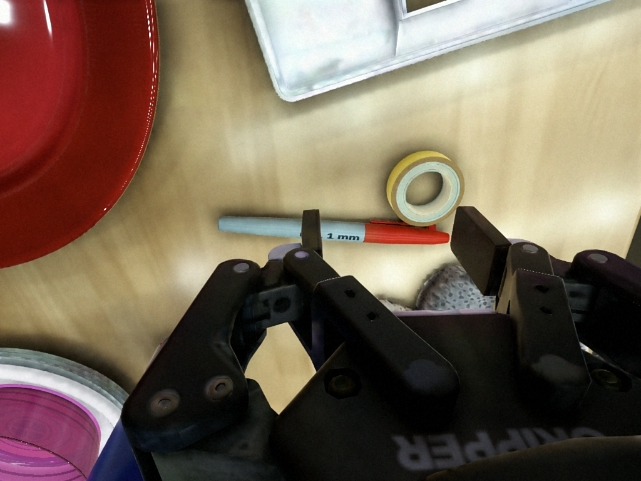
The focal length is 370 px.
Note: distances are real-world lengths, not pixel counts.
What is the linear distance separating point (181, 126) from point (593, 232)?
268mm

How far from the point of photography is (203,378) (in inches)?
2.95

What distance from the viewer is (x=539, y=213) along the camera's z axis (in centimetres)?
23.8

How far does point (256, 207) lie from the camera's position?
0.222m

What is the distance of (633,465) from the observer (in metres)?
0.035

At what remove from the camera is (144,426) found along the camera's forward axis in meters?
0.065

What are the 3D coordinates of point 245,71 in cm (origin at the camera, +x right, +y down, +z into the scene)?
(-3.8, -8.5, 18.6)

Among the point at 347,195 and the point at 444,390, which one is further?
the point at 347,195

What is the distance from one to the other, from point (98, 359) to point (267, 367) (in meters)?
0.124

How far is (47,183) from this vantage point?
0.618ft

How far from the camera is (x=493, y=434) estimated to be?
66 mm

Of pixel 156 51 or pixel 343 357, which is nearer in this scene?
pixel 343 357

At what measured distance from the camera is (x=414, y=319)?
9.4 centimetres

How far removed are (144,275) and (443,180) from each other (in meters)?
0.198

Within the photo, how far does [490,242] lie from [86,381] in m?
0.267

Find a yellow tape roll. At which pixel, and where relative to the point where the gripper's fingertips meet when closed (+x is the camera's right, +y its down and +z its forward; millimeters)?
(449,206), offset (47, -12, 49)

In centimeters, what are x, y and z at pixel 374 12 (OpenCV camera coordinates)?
(2.4, -10.2, 16.6)

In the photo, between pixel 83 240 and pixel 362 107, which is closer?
pixel 362 107
